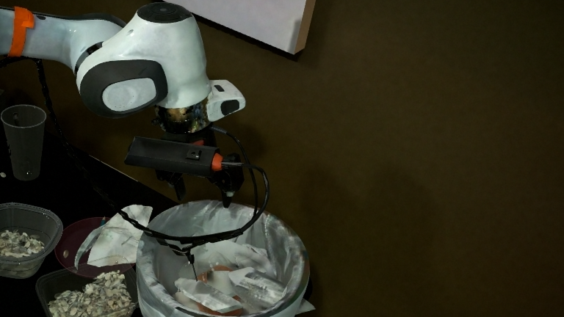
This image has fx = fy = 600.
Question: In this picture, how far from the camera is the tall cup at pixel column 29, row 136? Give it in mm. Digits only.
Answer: 1379

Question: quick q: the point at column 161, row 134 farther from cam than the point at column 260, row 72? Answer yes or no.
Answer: Yes.

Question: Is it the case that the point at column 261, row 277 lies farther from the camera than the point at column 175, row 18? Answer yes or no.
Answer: Yes.

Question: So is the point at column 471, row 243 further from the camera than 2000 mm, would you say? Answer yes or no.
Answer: No.

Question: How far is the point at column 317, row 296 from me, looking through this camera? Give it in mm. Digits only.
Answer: 1408

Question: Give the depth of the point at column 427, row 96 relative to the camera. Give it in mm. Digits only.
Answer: 1064

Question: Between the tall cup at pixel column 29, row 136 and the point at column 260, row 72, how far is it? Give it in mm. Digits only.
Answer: 570

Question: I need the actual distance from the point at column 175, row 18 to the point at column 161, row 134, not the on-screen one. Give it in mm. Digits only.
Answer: 681

